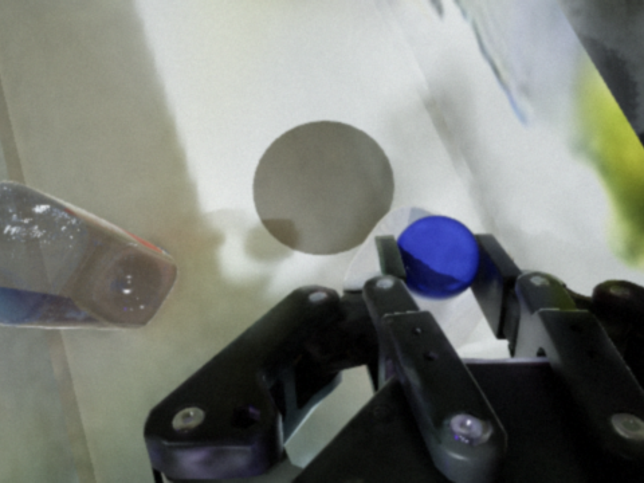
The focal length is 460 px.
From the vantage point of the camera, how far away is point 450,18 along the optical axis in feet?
0.947

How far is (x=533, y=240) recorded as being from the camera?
0.961 ft

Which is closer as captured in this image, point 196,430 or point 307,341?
point 196,430

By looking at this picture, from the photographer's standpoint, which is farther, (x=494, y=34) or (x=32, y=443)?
(x=32, y=443)

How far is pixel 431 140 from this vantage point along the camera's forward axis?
0.353 m

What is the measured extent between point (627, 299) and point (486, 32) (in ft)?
0.630

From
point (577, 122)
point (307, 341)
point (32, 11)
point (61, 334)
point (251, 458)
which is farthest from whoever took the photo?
point (32, 11)

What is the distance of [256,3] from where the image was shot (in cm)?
39.8

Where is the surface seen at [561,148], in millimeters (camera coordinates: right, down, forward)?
(119, -46, 221)

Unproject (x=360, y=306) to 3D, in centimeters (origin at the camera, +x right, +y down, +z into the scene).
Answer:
(1.1, 1.8, 12.4)

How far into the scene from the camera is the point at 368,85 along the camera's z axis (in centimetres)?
37.1

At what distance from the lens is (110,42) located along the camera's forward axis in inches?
15.84

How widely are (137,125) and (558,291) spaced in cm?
35.6

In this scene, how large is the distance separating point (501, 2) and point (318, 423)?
277 mm

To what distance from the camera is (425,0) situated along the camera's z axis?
31.6 cm

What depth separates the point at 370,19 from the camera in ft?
1.257

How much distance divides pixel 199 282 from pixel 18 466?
0.150 m
